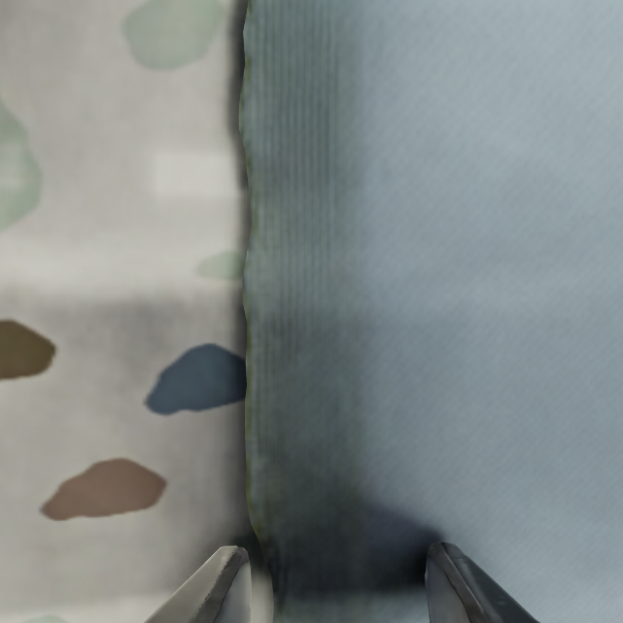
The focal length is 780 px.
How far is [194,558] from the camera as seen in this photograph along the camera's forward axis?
0.146 meters

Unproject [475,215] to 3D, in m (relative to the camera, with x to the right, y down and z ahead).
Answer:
(0.025, -0.015, 0.117)

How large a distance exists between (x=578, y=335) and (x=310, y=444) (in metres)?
0.048

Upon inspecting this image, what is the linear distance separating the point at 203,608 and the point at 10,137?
0.231 ft

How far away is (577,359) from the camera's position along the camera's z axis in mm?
131

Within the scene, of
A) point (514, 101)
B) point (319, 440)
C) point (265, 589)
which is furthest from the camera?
point (265, 589)

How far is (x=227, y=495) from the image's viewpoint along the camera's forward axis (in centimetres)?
14.1

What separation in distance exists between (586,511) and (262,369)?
0.068 m

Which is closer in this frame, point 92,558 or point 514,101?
point 514,101

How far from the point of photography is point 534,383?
13.2cm

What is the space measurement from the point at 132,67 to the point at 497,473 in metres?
0.090

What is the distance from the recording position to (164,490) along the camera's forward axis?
0.455ft

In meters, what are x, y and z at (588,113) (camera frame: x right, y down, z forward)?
(0.041, -0.029, 0.113)

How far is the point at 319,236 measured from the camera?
4.58 inches

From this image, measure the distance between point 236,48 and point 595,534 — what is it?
0.357ft

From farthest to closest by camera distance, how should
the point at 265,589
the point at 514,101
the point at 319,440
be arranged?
the point at 265,589 → the point at 319,440 → the point at 514,101

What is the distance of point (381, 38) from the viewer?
10.5 cm

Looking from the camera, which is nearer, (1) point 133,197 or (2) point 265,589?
(1) point 133,197

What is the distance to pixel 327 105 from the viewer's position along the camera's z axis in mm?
108

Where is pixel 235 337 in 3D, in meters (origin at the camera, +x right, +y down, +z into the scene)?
(-0.012, 0.004, 0.128)

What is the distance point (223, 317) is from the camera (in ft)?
0.415

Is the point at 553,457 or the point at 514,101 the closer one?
the point at 514,101

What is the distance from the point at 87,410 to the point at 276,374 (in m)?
0.032
